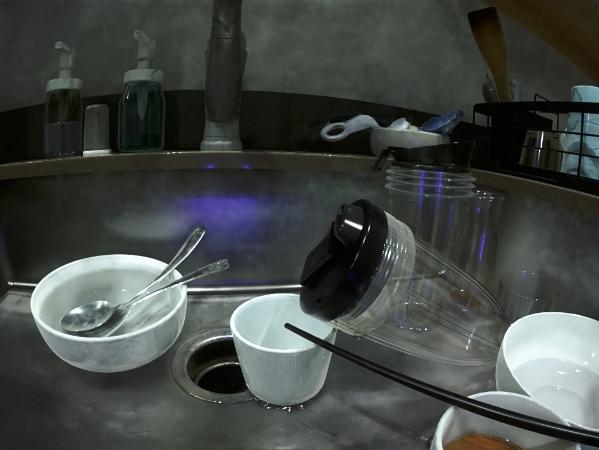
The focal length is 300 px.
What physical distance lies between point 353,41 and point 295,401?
572mm

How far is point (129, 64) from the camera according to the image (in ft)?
1.36

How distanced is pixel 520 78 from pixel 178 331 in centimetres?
93.6

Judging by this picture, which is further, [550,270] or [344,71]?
[344,71]

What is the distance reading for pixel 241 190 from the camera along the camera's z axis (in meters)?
0.37

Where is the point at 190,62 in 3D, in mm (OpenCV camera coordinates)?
(-186, -278, 441)

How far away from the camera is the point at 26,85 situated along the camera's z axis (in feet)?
1.19

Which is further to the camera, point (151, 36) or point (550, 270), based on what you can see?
point (151, 36)

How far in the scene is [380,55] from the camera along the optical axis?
0.51 metres

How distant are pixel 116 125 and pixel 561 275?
66.9 cm

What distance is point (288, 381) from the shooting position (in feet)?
0.68

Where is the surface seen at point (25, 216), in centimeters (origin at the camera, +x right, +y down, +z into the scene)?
(-38.6, -1.2, 29.9)

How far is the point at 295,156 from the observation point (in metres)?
0.36

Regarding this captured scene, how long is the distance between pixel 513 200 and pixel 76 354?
50.5 centimetres

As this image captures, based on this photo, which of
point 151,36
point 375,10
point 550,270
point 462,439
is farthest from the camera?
point 375,10

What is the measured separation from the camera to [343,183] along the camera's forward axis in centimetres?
39.6

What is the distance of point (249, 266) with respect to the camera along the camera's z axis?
391 mm
